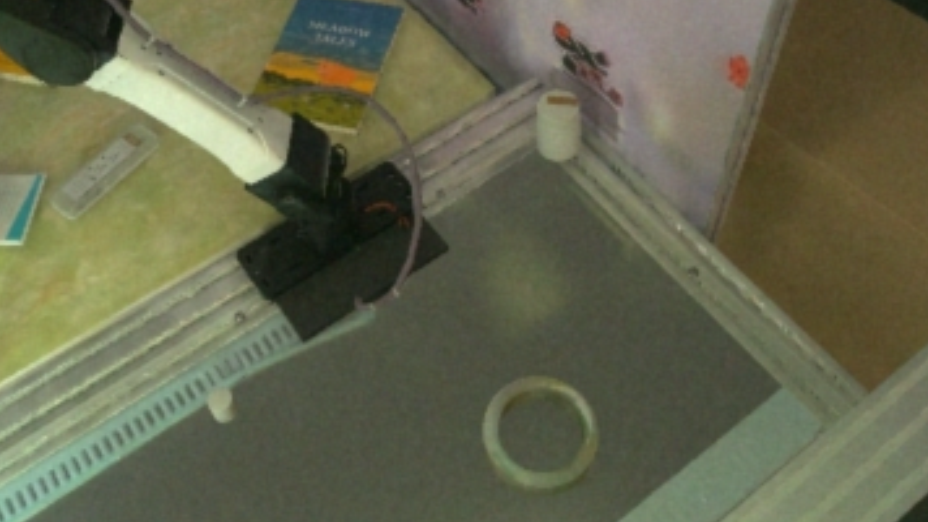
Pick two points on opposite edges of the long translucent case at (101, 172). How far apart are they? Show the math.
Physical size ≈ 13.8 cm
Opposite edges: (57, 211), (151, 130)
Size in pixels = √((151 - 57)² + (211 - 130)²) = 124 px
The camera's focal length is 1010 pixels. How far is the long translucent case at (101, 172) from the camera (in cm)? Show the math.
Depth = focal length × physical size / size in pixels = 1010 × 13.8 / 124 = 112.4 cm
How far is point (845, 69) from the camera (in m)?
1.214
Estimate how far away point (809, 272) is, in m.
1.254
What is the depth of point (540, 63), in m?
1.202
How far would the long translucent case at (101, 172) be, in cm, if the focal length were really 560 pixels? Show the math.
Depth = focal length × physical size / size in pixels = 560 × 13.8 / 124 = 62.3 cm
